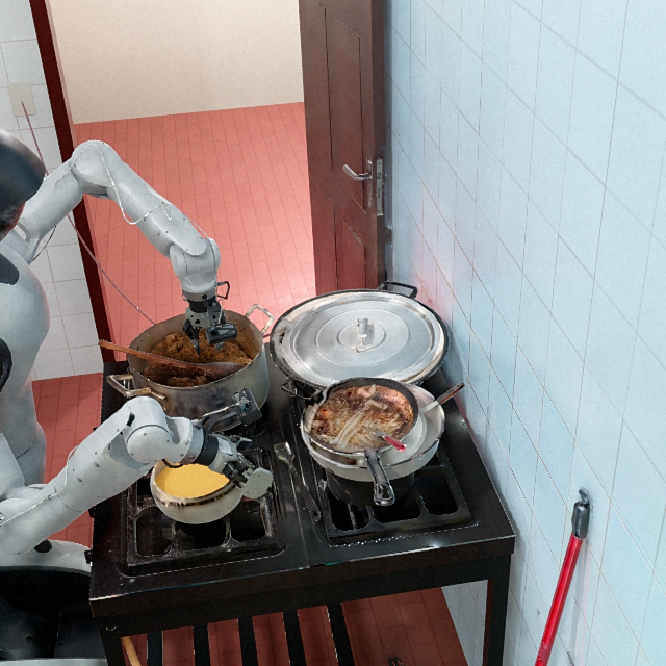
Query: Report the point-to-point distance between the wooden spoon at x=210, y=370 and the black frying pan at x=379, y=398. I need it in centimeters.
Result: 43 cm
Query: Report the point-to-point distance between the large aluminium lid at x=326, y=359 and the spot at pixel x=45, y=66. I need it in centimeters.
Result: 166 cm
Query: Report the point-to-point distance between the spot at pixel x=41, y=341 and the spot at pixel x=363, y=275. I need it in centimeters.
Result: 139 cm
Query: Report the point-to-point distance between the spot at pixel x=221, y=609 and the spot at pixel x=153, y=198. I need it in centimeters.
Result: 91 cm
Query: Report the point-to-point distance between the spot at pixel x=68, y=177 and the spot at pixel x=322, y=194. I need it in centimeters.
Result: 142 cm
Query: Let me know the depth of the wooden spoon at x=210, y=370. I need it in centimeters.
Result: 229 cm
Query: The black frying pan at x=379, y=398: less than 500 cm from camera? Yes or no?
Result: Yes
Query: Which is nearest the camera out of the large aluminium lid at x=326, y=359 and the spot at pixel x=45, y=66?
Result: The large aluminium lid at x=326, y=359
